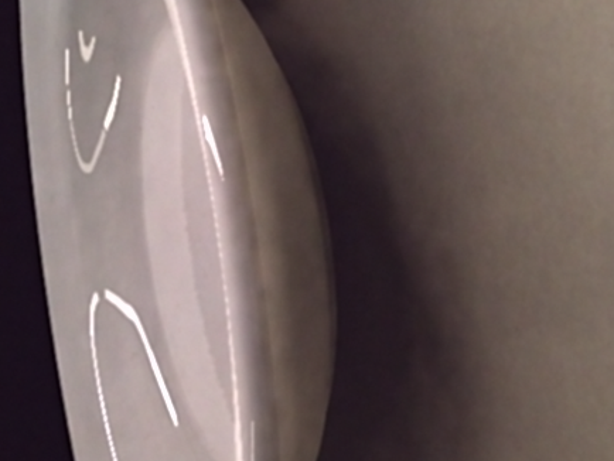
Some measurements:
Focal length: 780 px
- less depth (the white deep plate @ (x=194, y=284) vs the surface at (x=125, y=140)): white deep plate @ (x=194, y=284)
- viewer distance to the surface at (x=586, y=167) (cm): 8.5
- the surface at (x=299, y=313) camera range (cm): 11.9
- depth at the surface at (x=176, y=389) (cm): 22.5
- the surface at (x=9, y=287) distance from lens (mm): 1479
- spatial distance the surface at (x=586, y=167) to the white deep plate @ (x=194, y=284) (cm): 12.7
